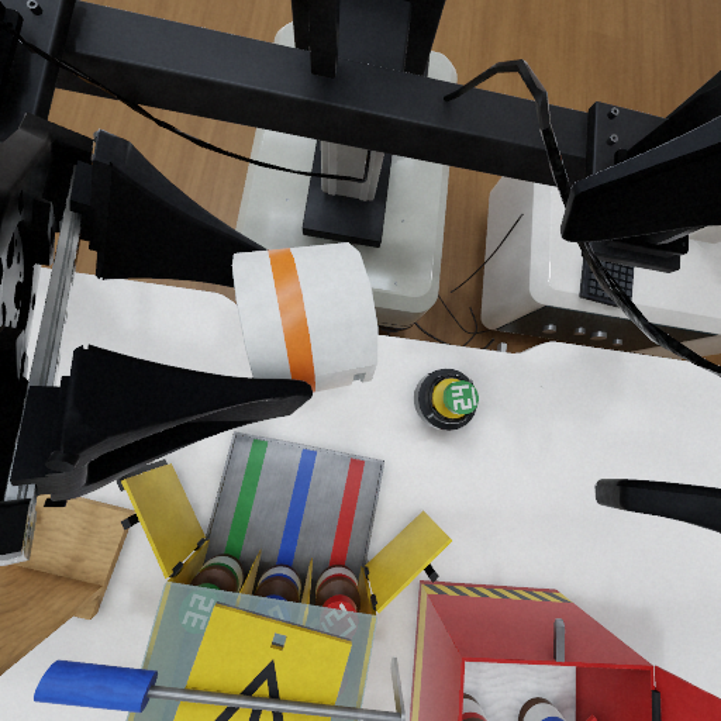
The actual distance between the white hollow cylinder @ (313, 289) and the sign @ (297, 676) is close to 283 mm.
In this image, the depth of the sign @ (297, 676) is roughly 232 mm.
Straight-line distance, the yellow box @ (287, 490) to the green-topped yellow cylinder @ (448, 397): 192 mm.
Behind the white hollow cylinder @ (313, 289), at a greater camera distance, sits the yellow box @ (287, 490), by 220 mm.
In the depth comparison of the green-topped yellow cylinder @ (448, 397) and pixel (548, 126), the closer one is pixel (548, 126).
